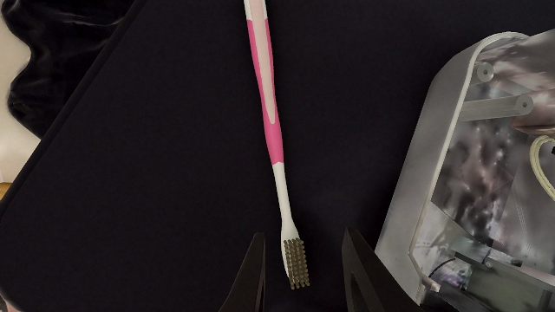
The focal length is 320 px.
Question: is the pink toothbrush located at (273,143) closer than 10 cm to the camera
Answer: no

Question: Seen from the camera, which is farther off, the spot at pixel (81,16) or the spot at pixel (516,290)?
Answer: spot at pixel (81,16)

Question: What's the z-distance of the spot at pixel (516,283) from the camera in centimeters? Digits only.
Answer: 15.6

